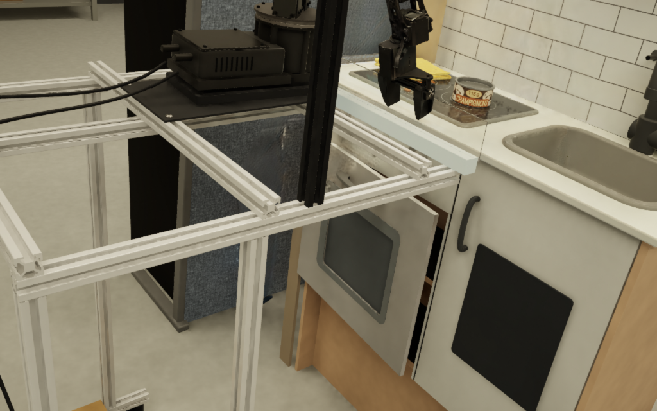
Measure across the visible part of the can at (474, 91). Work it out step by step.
True size ≈ 6.2 cm
Edge pixels: (453, 88), (492, 95)
Size in pixels = √((492 − 453)² + (95 − 88)²) = 40 px
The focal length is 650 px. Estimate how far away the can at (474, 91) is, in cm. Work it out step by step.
Distance = focal length × true size ÷ size in pixels = 650 × 6.2 ÷ 40 = 100.8 cm
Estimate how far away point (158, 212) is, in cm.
157.5
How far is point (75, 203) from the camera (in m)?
1.99
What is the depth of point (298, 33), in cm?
84.2
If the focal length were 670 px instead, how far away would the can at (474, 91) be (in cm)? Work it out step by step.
Distance = focal length × true size ÷ size in pixels = 670 × 6.2 ÷ 40 = 103.8 cm
